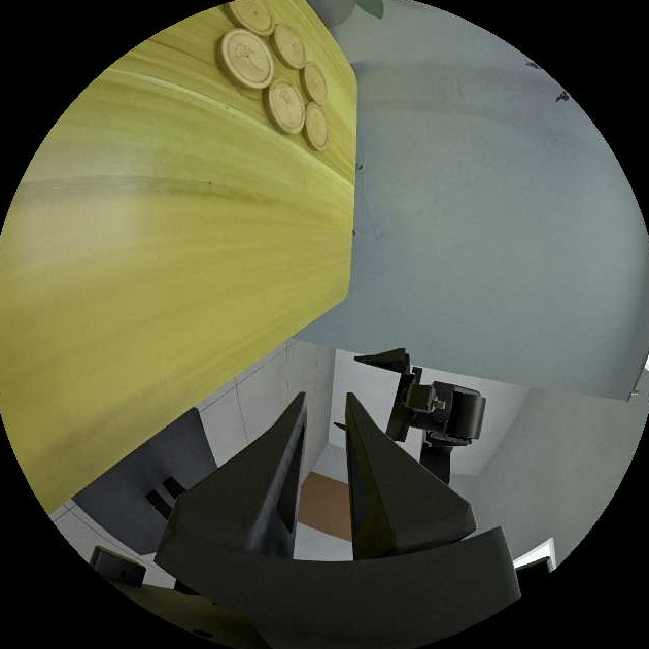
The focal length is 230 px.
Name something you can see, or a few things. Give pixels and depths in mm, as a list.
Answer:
- wooden coaster (310, 86): 193 mm

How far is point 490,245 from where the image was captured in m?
0.398

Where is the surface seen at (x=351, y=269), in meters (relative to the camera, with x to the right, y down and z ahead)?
(0.066, -0.133, 0.547)

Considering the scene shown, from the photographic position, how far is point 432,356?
0.532m

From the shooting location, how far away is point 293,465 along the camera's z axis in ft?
0.271

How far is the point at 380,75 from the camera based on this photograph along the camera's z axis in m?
0.314

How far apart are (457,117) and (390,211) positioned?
313 mm

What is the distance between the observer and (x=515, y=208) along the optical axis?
0.346 m

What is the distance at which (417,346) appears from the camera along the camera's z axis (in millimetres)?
540

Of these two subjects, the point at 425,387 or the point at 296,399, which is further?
the point at 425,387

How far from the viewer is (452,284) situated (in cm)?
46.2

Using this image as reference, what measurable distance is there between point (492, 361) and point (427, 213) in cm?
38.9

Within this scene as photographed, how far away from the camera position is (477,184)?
37.1cm

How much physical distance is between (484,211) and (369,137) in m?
0.322

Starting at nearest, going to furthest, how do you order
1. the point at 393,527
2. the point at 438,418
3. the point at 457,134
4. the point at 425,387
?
the point at 393,527 → the point at 425,387 → the point at 438,418 → the point at 457,134

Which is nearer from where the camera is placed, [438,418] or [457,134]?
[438,418]

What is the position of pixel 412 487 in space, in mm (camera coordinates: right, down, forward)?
(20, 37, 40)

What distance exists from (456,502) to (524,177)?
2.066 ft
